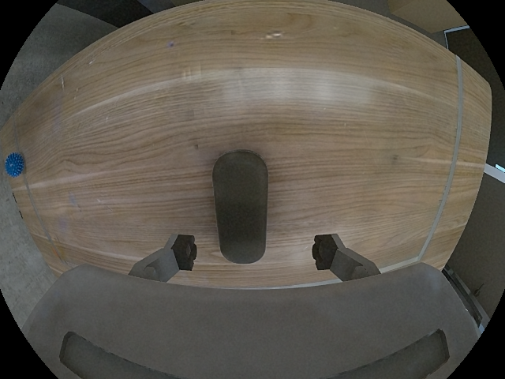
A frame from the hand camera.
<question>How wide do my fingers need to spread to hold the black glasses case at (x=250, y=181)? In centimeters, please.</question>
<answer>Somewhere near 6.2 centimeters.</answer>
<question>distance camera the black glasses case at (x=250, y=181)
In centimeters, please.</question>
<answer>I'd estimate 19.9 centimeters.</answer>
